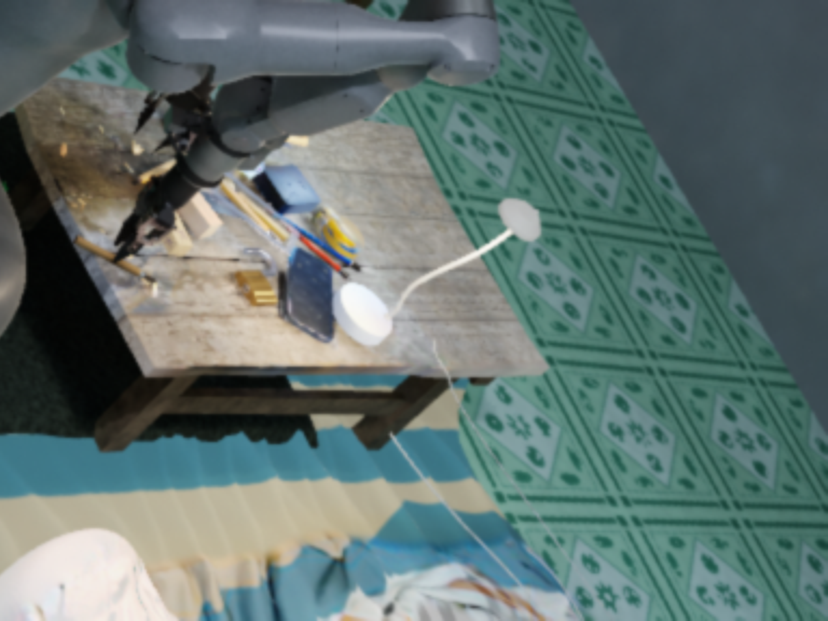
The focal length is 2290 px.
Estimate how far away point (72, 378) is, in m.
3.384
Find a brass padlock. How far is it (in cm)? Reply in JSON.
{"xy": [261, 294], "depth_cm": 332.6}
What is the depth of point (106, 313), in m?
3.546
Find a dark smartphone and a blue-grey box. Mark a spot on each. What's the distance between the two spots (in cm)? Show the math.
Dark smartphone: pixel (315, 305), depth ≈ 341.1 cm
Blue-grey box: pixel (298, 199), depth ≈ 353.4 cm
Offset across the image ≈ 16.5 cm
Depth offset = 353.4 - 341.1 = 12.3 cm
Distance = sqrt(offset across the image^2 + depth offset^2) = sqrt(16.5^2 + 12.3^2) = 20.6 cm
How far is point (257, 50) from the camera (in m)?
2.663
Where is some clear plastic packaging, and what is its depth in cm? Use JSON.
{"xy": [285, 242], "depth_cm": 345.1}
